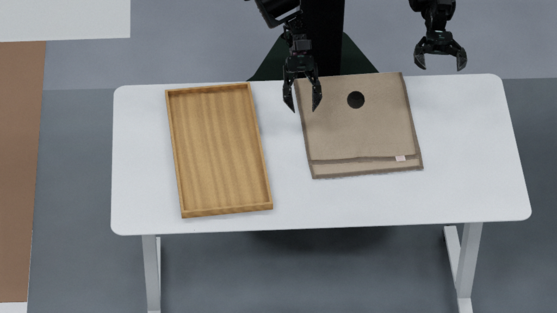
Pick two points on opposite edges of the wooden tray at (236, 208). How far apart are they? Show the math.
Actual size: about 25.2 cm
Edges: (181, 214), (270, 205)
Apparent size = sqrt((270 - 181)^2 + (214 - 205)^2) = 89 px
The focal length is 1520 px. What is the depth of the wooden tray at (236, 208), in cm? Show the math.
Depth = focal length * actual size / apparent size = 1520 * 25.2 / 89 = 430.4 cm
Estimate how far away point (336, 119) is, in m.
4.565
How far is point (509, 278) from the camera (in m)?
5.183
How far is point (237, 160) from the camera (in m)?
4.441
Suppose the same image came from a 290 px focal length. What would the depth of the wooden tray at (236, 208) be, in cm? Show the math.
Depth = focal length * actual size / apparent size = 290 * 25.2 / 89 = 82.1 cm
